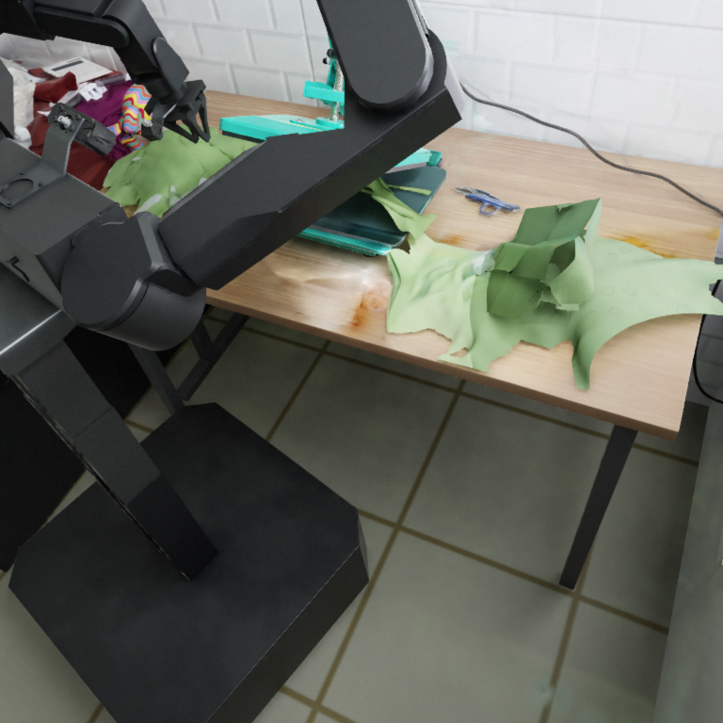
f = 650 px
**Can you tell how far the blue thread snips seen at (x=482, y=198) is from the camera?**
About 1.23 metres

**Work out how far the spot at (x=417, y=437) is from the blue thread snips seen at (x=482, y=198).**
About 0.79 metres

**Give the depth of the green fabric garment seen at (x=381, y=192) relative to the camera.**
About 1.18 metres

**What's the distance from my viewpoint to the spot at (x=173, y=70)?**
About 1.08 metres

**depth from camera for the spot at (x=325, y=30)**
About 1.41 metres

